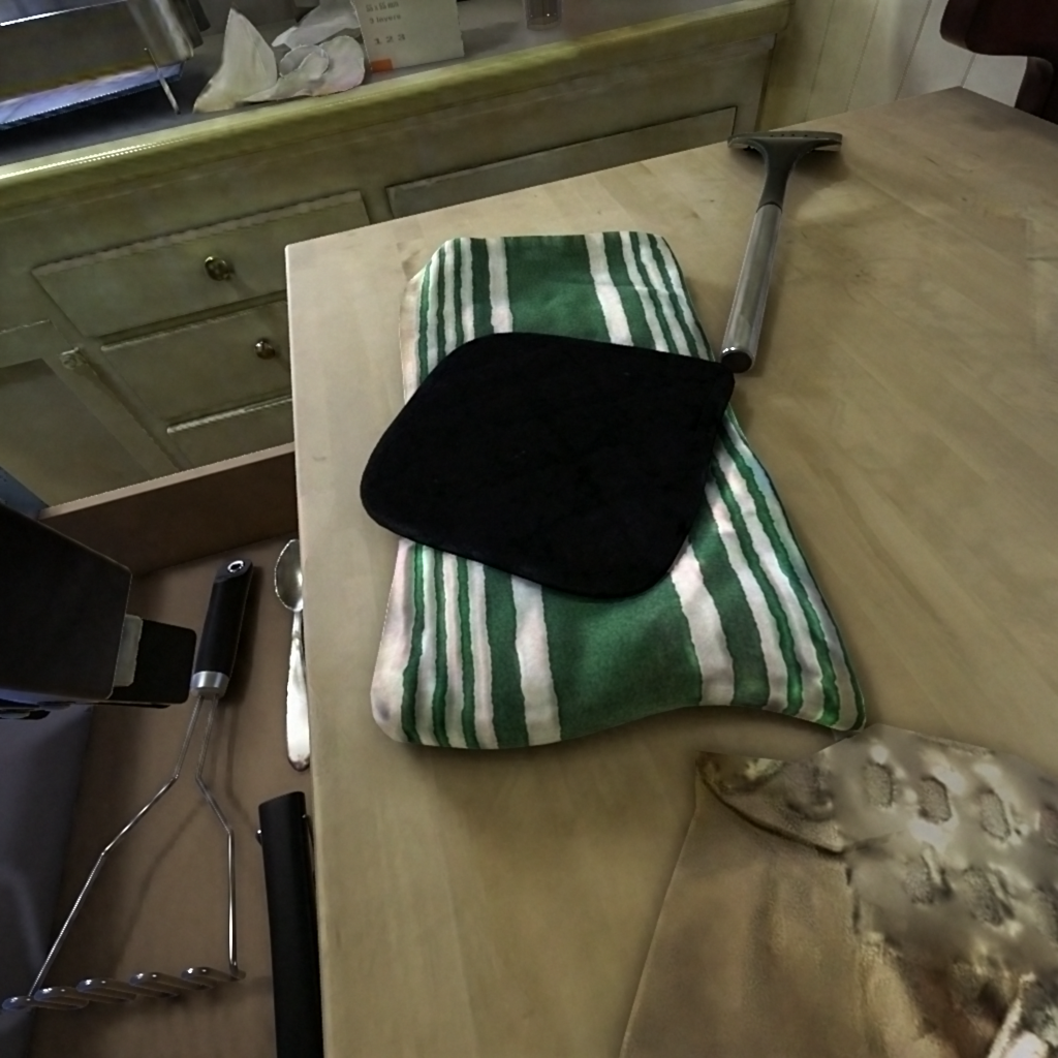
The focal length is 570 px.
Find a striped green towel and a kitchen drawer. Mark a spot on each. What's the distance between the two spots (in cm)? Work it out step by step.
Striped green towel: at (474, 688), depth ≈ 21.4 cm
Kitchen drawer: at (115, 306), depth ≈ 85.0 cm
Difference in the image plane ≈ 71.2 cm
Depth difference = 85.0 - 21.4 = 63.6 cm
Total distance = sqrt(difference in the image plane^2 + depth difference^2) = sqrt(71.2^2 + 63.6^2) = 95.5 cm
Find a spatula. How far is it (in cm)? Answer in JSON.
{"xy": [756, 271], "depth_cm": 36.0}
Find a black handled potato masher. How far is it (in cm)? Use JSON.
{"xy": [216, 667], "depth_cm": 43.0}
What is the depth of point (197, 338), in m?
0.924
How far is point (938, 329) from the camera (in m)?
0.341
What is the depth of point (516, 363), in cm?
31.7
